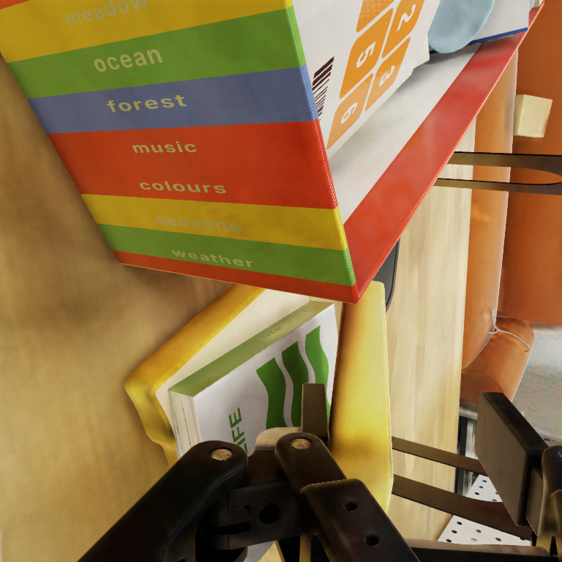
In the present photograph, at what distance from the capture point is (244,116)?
0.11m

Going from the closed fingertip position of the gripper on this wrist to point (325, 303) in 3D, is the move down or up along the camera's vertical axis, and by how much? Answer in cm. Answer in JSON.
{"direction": "up", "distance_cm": 3.2}

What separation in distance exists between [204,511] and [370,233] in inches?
3.50

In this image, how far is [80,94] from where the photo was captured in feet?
0.44

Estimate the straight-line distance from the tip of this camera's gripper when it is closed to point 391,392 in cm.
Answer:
28.6

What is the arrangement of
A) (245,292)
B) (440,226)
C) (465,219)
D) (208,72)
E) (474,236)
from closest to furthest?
(208,72) → (245,292) → (440,226) → (465,219) → (474,236)

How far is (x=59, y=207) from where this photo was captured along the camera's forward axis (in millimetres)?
160

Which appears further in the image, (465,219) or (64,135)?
(465,219)

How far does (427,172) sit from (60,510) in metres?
0.17

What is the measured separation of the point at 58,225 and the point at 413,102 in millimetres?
156

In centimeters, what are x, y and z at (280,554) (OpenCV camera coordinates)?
(0.0, 6.4, 11.8)

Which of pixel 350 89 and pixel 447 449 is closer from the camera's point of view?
pixel 350 89

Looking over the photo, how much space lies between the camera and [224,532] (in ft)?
0.38

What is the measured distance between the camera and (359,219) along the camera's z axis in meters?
0.16

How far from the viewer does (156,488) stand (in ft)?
0.34

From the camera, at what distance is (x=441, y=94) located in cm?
22.4

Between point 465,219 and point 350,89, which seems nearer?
point 350,89

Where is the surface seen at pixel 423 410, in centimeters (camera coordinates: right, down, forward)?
(15.0, 13.7, 53.2)

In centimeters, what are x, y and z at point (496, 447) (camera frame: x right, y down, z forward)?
(6.1, 4.7, 14.4)

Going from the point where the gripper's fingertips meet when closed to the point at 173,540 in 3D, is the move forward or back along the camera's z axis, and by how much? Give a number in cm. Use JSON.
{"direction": "back", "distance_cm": 7.7}

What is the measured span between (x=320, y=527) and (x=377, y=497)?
0.05m

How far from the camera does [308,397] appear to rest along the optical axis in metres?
0.15

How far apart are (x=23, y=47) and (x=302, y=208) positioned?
0.09 metres

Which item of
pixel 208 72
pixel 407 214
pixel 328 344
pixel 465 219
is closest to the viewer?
pixel 208 72

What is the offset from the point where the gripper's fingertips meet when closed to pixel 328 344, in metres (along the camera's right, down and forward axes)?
(-0.015, -0.011, 0.088)

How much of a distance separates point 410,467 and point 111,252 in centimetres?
44.1

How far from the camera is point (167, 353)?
0.20m
